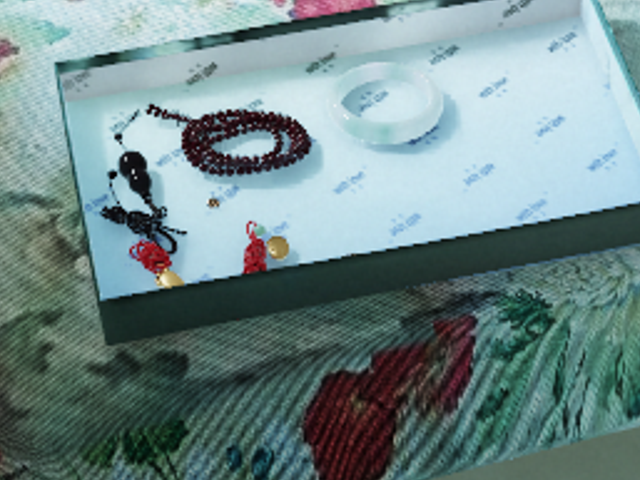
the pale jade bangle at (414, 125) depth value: 156 centimeters.
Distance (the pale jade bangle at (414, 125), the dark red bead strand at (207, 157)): 13 centimeters.
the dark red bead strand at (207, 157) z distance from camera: 155 centimeters.
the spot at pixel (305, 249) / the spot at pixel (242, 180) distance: 7 centimeters.
